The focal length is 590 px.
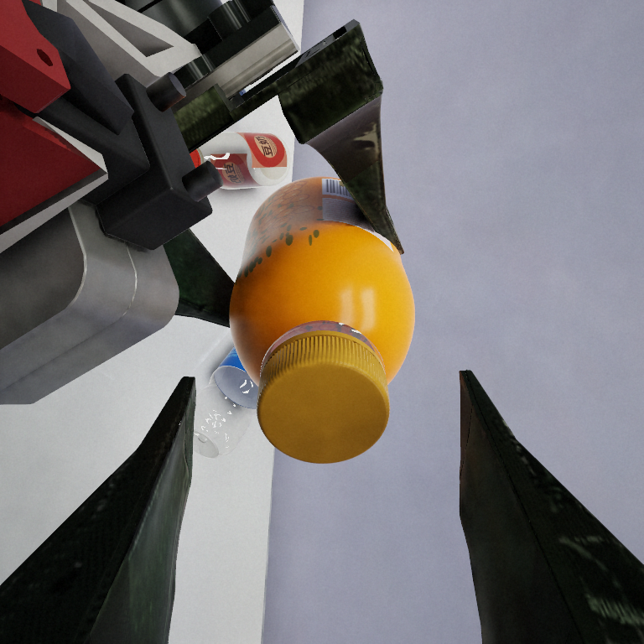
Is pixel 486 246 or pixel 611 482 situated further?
pixel 486 246

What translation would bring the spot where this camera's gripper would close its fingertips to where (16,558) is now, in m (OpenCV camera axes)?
(-0.235, 0.159, 0.295)

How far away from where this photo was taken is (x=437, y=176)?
0.659 meters

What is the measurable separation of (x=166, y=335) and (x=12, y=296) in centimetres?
51.7

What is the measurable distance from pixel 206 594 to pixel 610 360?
0.452 m

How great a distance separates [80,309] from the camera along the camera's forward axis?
0.081 meters

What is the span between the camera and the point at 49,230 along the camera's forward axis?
0.269ft

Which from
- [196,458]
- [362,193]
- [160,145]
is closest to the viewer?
[160,145]

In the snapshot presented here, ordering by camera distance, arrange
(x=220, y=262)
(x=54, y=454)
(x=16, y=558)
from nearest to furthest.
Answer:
(x=16, y=558) < (x=54, y=454) < (x=220, y=262)

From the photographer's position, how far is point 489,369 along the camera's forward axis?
1.919ft

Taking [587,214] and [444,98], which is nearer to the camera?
[587,214]

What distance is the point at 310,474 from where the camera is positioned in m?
0.689

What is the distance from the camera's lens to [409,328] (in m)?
0.192

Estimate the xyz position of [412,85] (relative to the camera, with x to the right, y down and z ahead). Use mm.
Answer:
(107, -280, 702)

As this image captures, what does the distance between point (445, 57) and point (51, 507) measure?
2.016 ft

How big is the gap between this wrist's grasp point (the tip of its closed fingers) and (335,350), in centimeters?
1.7

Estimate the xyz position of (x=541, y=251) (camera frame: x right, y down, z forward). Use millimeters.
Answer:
(213, -68, 575)

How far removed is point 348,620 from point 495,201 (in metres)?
0.467

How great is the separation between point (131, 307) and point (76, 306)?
1.1 cm

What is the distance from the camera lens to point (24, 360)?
3.47 inches

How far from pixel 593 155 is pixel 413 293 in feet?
0.723

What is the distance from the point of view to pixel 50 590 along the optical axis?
9.7 centimetres

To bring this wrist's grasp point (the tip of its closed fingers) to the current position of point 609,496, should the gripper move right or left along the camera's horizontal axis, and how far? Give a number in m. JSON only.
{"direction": "right", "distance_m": 0.244}

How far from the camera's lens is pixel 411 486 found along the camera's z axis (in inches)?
24.09

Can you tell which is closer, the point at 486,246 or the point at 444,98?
the point at 486,246

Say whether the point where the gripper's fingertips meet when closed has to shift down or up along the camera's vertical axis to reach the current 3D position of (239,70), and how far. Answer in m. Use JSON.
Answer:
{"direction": "up", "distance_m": 0.076}

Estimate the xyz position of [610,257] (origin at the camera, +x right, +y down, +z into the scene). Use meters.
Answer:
(0.262, -0.059, 0.537)
